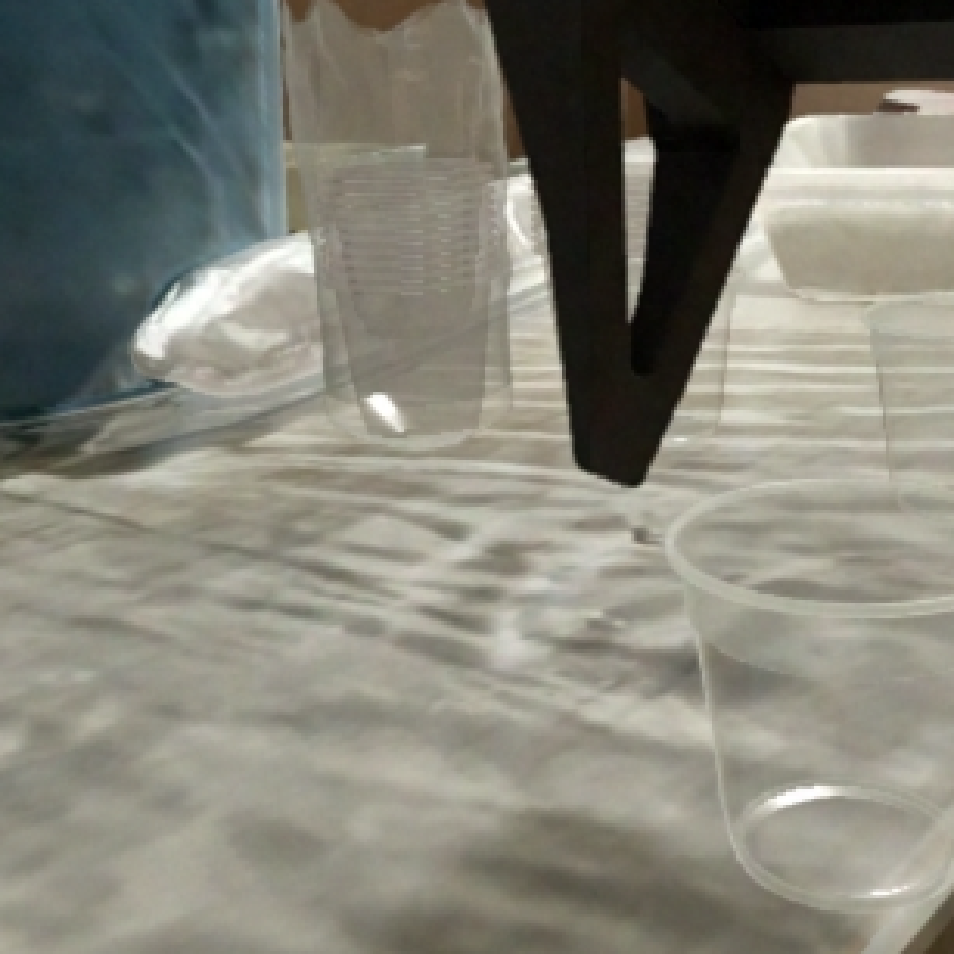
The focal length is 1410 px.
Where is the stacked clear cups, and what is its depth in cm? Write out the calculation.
Location: (427, 97)
Endpoints: (387, 31), (436, 447)
Size in pixels = √((436 - 387)² + (447 - 31)²) = 419 px
Physical size ≈ 10.6 cm
Depth = focal length · physical size / size in pixels = 1410 · 10.6 / 419 = 35.7 cm
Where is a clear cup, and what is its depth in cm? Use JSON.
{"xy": [856, 738], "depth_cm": 16.5}
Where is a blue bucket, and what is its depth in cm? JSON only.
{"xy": [41, 163], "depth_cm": 40.9}
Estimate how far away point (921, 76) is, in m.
0.222
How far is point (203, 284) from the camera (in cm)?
42.0
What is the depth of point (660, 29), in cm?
19.7
